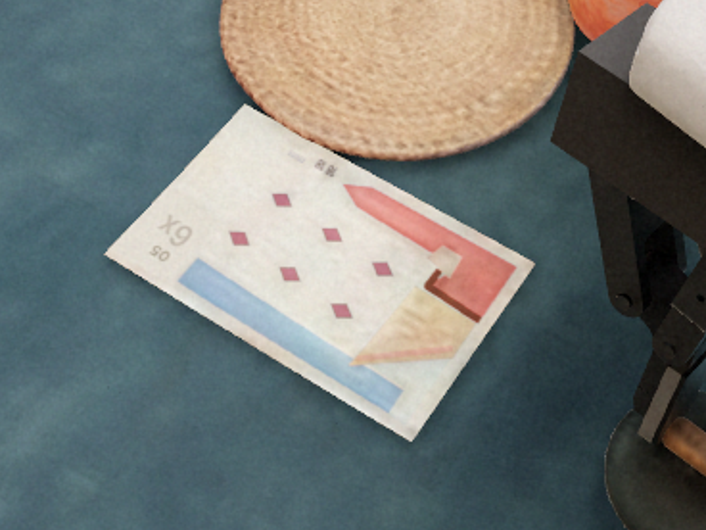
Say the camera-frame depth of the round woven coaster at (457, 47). 60.7cm
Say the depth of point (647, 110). 27.2cm
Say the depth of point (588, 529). 49.5cm
